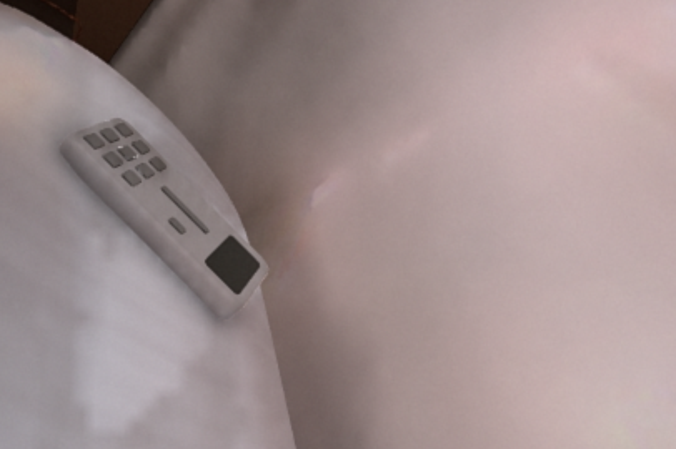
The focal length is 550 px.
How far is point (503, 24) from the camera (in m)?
0.59
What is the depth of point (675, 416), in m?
0.36
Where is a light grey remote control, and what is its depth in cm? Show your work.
Position in the image: (215, 256)
Opposite edges: (82, 128), (249, 297)
Size in the image = √((249 - 82)² + (297 - 128)²) = 238 px
Physical size ≈ 14.9 cm
Distance = focal length · physical size / size in the image = 550 · 14.9 / 238 = 34.4 cm
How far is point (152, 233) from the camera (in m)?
0.34
